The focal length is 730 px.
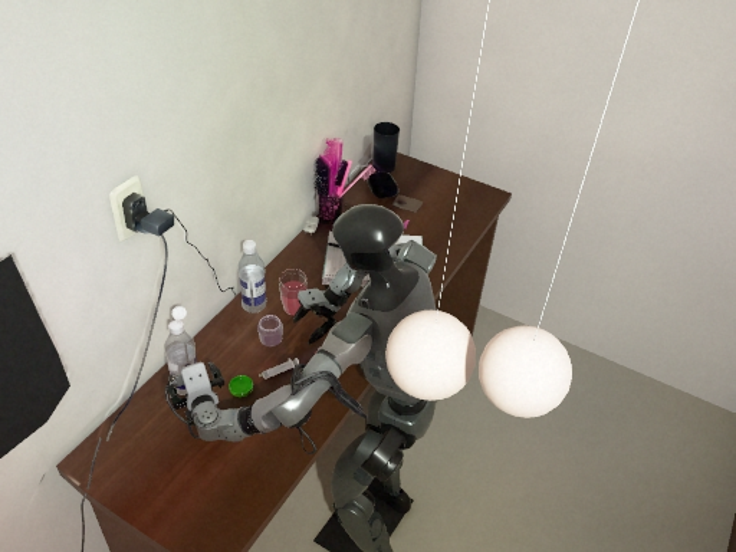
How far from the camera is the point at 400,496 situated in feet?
7.618

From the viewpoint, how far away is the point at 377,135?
7.680ft

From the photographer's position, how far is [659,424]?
2.654 meters

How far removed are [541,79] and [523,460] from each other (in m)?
1.285

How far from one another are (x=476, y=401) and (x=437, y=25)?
1.341 metres

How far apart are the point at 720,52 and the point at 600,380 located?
4.228 ft

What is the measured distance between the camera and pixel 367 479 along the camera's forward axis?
70.85 inches

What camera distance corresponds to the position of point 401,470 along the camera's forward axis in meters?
2.460

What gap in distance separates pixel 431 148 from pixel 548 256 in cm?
59.7

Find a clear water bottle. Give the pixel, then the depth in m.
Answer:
(250, 268), 1.822 m

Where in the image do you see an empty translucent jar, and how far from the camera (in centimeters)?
[265, 328], 187.5 centimeters

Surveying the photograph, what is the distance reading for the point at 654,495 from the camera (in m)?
2.440

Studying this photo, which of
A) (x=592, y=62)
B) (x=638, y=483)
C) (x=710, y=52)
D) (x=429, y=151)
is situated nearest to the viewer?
(x=710, y=52)

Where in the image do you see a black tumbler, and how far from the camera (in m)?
(385, 160), 2.392 m

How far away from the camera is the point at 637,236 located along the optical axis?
248.8 cm

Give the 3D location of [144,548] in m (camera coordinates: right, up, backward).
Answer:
(-0.513, -0.625, -1.664)

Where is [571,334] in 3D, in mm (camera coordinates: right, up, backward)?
(813, -233, -2898)

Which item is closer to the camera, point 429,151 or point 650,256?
point 650,256

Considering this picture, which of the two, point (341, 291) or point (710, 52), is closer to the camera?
point (341, 291)

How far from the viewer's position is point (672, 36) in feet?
6.753

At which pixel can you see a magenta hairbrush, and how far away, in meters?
[327,187], 2.127 meters
